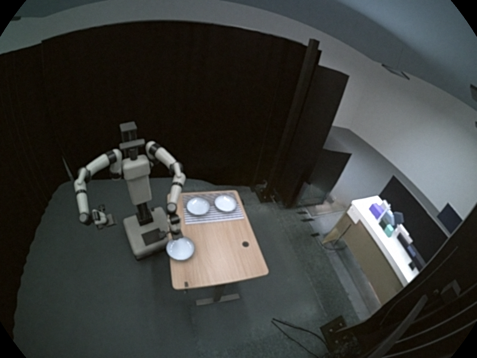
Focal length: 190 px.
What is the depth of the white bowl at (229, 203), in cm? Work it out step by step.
True size: about 17.9 cm
Opposite edges: (214, 203), (237, 203)
Apparent size = 237 - 214 = 23 px
Depth = focal length * true size / apparent size = 190 * 17.9 / 23 = 147.9 cm
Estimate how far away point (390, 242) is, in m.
1.344
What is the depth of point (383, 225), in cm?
146.0
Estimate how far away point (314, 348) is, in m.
1.148
